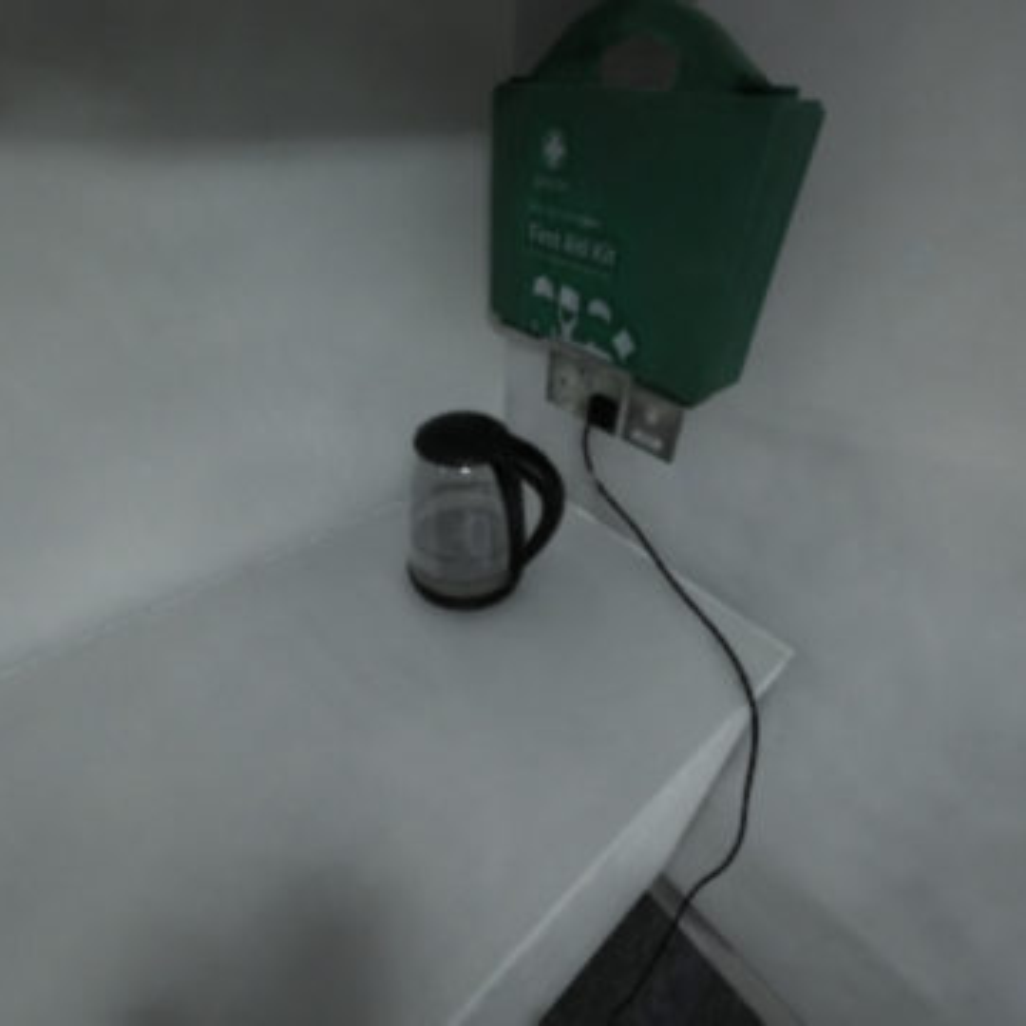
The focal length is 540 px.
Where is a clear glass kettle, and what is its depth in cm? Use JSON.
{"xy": [460, 460], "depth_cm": 59.5}
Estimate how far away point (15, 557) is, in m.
0.566
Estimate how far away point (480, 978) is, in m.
0.423
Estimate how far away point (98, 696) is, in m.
0.599
